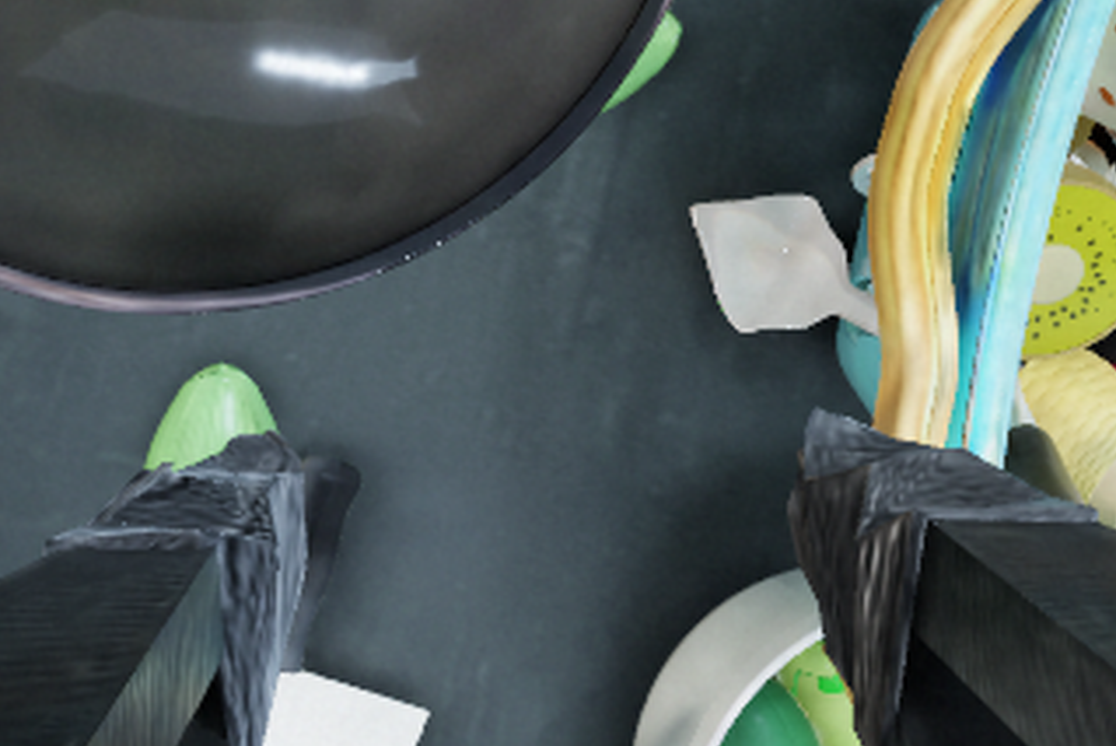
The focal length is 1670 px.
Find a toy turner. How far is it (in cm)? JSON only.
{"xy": [757, 250], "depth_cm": 43.2}
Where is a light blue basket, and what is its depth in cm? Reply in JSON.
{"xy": [956, 260], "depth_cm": 32.0}
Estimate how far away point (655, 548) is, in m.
0.437
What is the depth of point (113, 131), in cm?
17.5
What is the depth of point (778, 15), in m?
0.431
